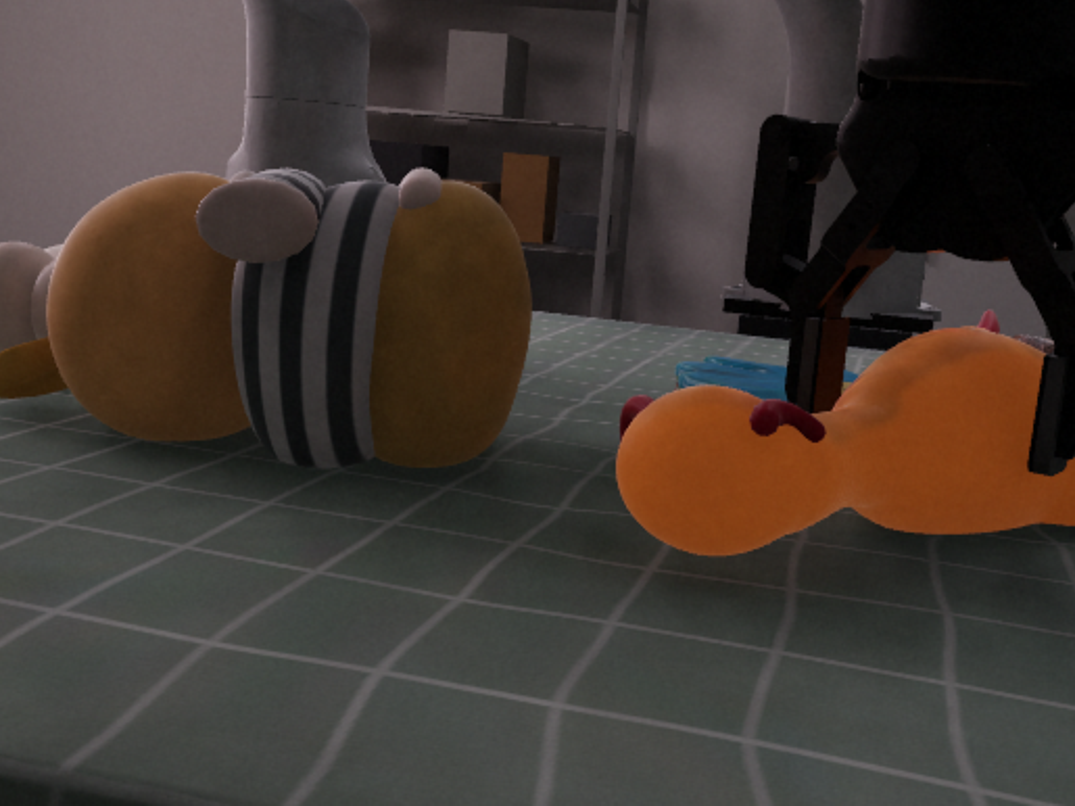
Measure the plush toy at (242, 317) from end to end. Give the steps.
True size ≈ 15.9 cm
Edges: (46, 317), (531, 317)
Size in pixels = 531 − 46 = 485 px
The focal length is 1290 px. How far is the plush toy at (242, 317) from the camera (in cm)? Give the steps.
Depth = focal length × true size ÷ size in pixels = 1290 × 15.9 ÷ 485 = 42.3 cm
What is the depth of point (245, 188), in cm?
38.4
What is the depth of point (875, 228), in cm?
41.9
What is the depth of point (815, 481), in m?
0.341
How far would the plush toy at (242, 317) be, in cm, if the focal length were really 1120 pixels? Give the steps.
Depth = focal length × true size ÷ size in pixels = 1120 × 15.9 ÷ 485 = 36.7 cm
